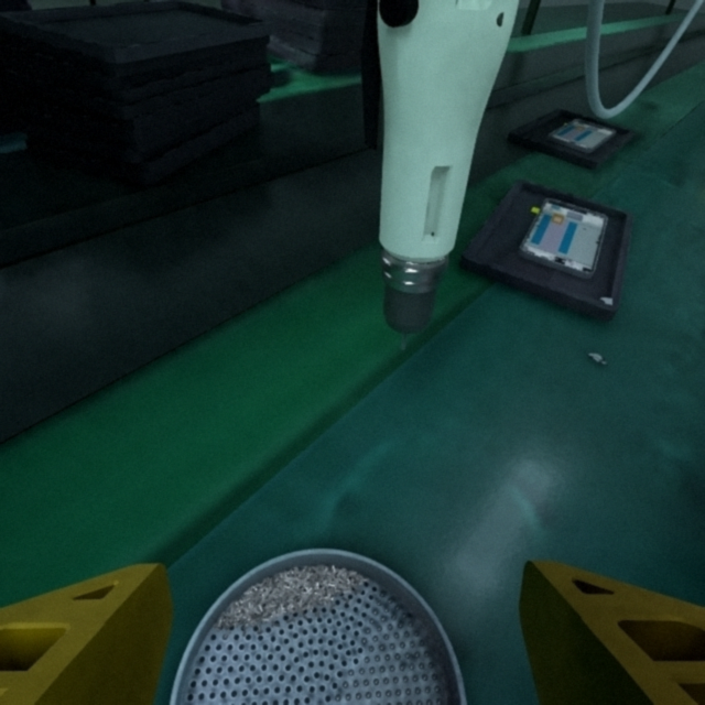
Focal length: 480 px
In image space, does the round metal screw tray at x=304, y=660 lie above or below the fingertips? below
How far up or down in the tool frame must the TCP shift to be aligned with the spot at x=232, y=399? 7.2 cm down
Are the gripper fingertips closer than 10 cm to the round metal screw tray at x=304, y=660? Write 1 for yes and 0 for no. 0
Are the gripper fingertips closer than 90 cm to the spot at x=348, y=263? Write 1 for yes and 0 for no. 1
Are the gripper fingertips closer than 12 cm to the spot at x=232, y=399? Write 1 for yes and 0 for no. 0
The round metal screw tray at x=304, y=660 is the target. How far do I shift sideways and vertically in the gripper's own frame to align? 1.9 cm to the left, then 12.9 cm down
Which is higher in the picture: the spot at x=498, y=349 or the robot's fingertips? the spot at x=498, y=349
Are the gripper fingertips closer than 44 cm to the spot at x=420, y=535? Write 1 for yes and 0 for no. 1
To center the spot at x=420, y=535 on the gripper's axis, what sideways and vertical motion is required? 3.9 cm to the right, then 11.8 cm down
